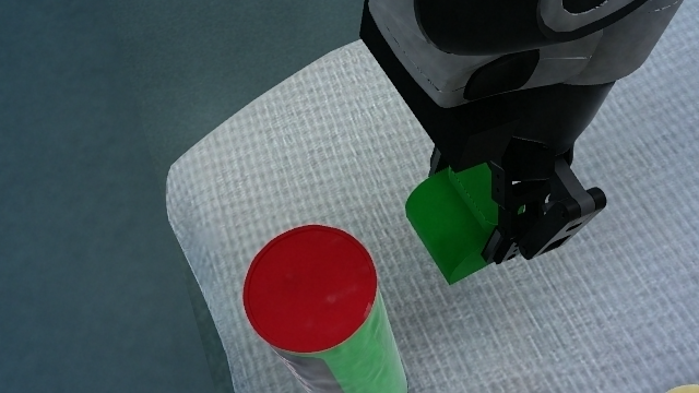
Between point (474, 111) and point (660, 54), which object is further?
point (660, 54)

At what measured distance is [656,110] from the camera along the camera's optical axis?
1.927ft

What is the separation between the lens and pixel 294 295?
33.3 cm

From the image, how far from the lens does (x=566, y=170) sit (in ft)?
1.142

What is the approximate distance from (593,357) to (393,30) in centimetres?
32.5

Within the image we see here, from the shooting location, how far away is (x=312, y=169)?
0.607m

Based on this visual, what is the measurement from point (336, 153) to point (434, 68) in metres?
0.354

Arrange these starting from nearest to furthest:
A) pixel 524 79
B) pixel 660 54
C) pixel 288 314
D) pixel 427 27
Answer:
pixel 427 27 < pixel 524 79 < pixel 288 314 < pixel 660 54

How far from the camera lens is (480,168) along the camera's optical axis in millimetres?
433

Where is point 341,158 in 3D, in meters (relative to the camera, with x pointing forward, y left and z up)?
(0.609, 0.007, 0.034)

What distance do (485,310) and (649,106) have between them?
0.238 meters

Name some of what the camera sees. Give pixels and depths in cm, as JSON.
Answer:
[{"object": "green snack tube", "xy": [308, 310], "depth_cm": 32.7}]

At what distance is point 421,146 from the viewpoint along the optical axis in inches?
23.72

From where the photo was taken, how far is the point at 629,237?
0.534m

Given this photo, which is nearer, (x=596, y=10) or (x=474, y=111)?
(x=596, y=10)

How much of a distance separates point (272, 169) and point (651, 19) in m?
0.399

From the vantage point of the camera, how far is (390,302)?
1.754 feet

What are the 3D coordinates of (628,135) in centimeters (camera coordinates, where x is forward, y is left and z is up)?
(57.9, -23.8, 5.2)
